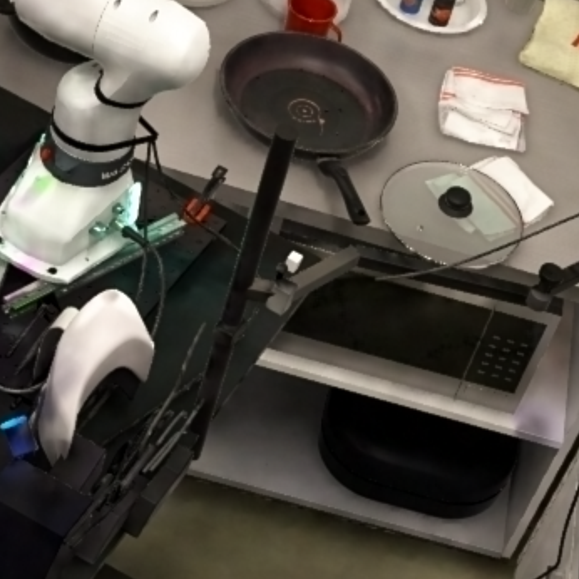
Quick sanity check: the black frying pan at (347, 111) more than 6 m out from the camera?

no

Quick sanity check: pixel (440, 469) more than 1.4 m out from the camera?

yes

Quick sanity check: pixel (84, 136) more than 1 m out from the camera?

yes

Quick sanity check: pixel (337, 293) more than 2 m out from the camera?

yes

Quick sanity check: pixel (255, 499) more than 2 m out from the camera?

yes

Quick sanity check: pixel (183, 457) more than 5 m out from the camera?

no

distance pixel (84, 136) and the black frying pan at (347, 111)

roughly 0.79 m

